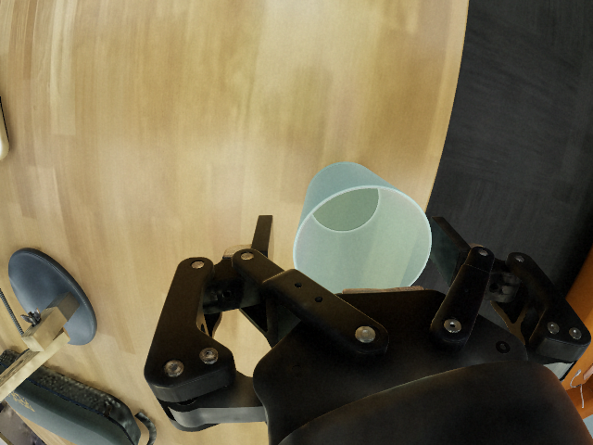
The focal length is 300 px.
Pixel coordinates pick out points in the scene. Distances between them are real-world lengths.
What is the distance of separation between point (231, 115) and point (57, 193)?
190 millimetres

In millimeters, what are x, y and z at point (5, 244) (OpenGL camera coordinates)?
(-364, -27, -255)

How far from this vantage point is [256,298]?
0.390ft

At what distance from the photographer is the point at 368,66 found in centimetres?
18.9

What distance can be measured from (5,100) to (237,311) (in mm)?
325

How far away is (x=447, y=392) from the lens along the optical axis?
0.120 feet

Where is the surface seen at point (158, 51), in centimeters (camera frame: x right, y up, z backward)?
(-10.0, 12.5, -18.2)

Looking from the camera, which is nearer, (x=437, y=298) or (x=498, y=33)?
(x=437, y=298)

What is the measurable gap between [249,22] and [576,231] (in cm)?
167.7

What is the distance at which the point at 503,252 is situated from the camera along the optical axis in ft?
3.589

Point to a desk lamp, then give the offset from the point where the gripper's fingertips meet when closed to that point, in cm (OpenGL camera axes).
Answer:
[55,326], offset (-27.6, -10.7, -5.6)

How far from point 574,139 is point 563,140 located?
81mm

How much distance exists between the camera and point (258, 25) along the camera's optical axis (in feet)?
0.580

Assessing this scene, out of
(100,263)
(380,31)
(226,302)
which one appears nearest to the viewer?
(226,302)

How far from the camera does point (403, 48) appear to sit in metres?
0.182

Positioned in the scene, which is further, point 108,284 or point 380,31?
point 108,284

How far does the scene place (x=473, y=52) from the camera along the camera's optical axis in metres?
0.770

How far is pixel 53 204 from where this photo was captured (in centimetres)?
23.3
